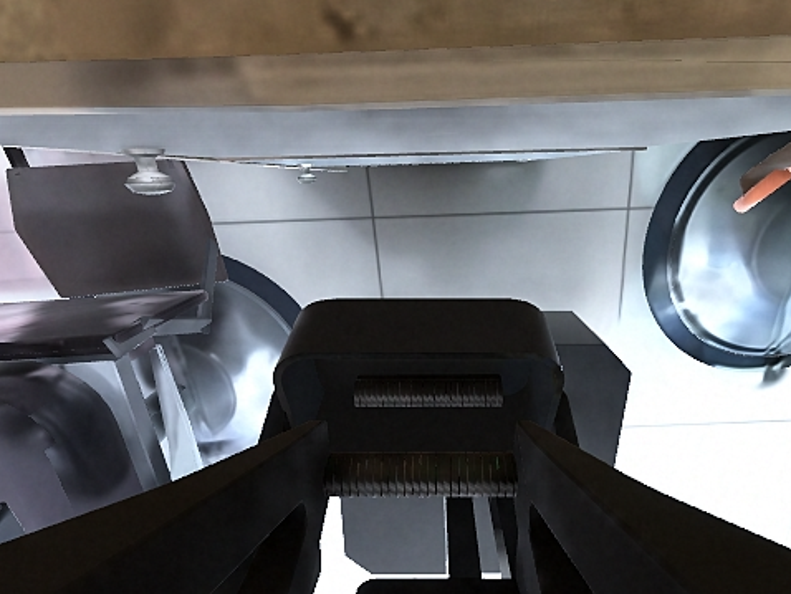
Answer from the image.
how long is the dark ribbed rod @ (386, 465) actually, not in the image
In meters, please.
0.035m
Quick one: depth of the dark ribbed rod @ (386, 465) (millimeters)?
74mm
